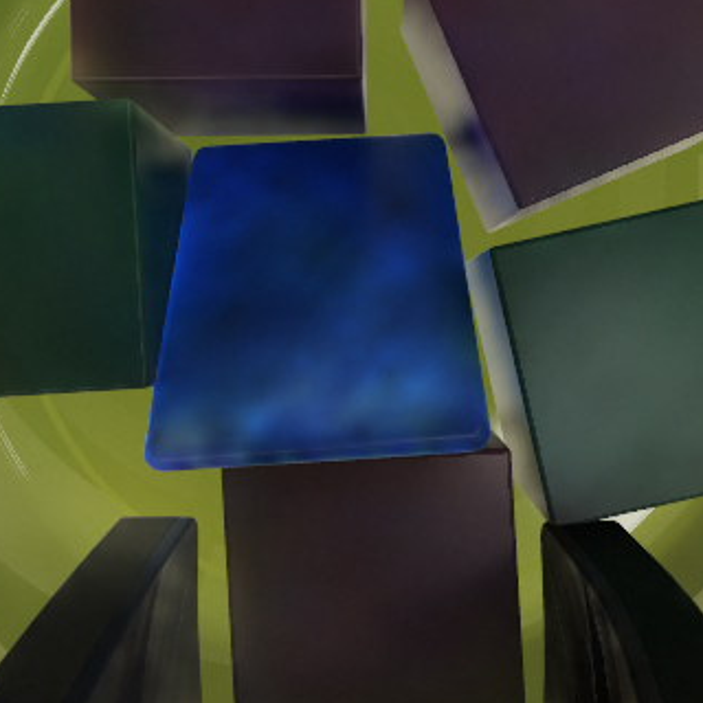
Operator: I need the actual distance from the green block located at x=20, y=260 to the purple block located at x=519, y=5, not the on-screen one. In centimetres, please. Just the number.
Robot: 4.8
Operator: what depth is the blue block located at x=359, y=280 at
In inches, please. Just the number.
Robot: 3.4
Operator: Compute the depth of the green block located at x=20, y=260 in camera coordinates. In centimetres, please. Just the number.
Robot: 7.9
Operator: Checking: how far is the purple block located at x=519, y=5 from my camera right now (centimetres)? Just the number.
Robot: 8.0
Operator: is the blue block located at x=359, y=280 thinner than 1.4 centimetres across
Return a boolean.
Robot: false
